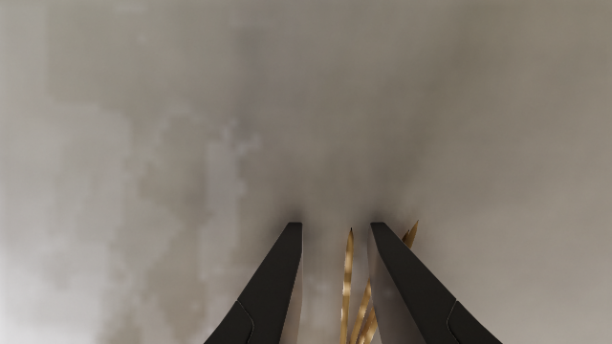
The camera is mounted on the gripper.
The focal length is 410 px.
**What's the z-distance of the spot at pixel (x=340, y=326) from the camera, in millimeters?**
approximately 138 mm

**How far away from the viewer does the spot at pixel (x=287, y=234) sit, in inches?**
approximately 4.2 in

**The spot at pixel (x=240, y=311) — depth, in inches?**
approximately 3.2 in

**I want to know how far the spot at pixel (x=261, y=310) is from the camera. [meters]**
approximately 0.081 m

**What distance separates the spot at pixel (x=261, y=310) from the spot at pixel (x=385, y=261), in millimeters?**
approximately 32 mm

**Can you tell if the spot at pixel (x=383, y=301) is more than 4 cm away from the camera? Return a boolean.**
true

